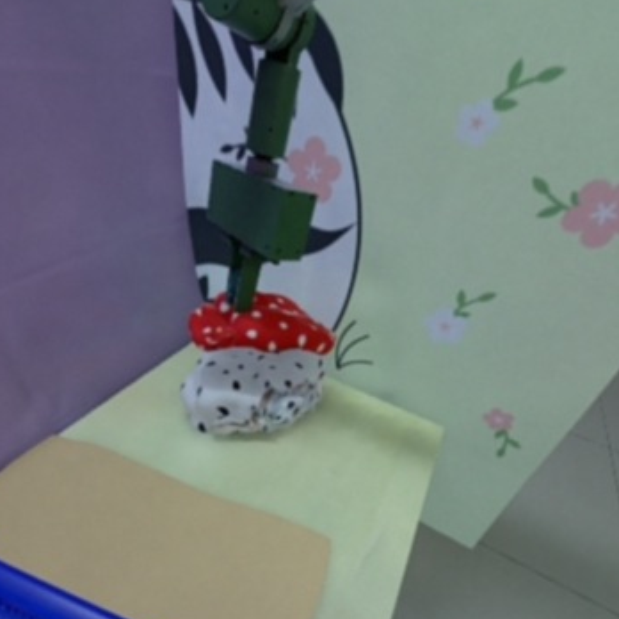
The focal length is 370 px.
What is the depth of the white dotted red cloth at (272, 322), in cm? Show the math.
Actual span: about 18.1 cm
Edges: (188, 320), (321, 324)
Apparent span = sqrt((321 - 188)^2 + (324 - 320)^2) = 133 px
Distance from the camera = focal length * actual span / apparent span = 370 * 18.1 / 133 = 50.4 cm
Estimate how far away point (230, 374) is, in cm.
54.4
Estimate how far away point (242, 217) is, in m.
0.409
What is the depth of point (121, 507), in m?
0.443
